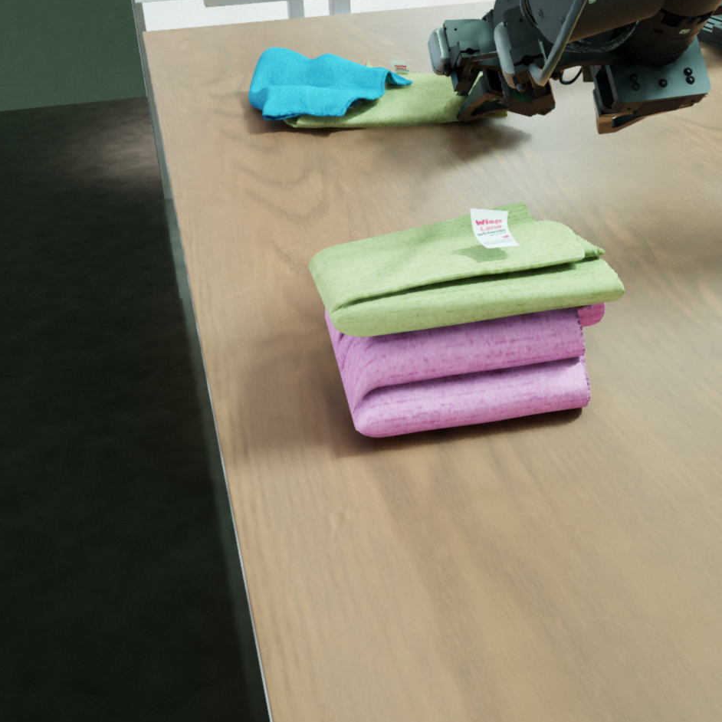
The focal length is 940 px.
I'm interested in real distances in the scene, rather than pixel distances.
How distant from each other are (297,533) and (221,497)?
124.3 centimetres

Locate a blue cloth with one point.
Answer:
(290, 83)

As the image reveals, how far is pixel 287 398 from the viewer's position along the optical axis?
554 mm

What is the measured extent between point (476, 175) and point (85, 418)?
1261mm

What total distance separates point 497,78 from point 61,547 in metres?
1.070

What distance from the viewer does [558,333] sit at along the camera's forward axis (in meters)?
0.503

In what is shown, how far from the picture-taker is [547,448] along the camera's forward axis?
0.499 m

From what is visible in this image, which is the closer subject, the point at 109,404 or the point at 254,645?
the point at 254,645

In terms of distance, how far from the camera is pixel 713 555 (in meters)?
0.423

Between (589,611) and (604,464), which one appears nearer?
(589,611)

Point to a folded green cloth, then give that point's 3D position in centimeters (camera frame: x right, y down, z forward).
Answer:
[396, 282], at (1.8, -4.0, 48.0)

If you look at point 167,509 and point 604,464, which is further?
point 167,509

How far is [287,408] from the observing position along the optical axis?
545 millimetres

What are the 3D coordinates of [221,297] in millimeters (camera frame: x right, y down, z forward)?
(-100, -45, 673)

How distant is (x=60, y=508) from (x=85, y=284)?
936 millimetres

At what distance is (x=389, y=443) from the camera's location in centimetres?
51.0

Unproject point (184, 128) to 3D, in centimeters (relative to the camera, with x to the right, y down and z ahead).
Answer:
(-19.5, -25.7, 104.3)

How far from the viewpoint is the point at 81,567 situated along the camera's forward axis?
1525 mm

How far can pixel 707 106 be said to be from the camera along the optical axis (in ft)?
3.370
